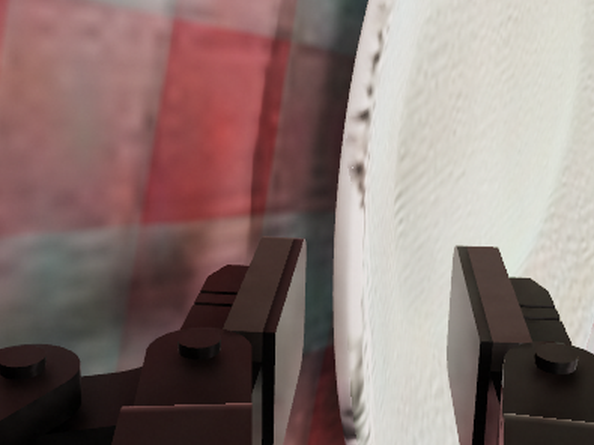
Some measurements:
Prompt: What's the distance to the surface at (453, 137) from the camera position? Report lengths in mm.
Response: 232 mm

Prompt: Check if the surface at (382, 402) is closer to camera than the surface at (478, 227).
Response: Yes

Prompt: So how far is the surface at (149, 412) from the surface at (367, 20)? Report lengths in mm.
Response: 93 mm

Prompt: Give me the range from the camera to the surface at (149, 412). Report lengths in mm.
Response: 93 mm

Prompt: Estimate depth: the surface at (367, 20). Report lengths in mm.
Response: 166 mm

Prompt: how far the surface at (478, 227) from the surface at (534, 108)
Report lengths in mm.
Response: 42 mm

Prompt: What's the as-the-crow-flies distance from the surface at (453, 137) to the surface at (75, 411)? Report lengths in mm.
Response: 141 mm

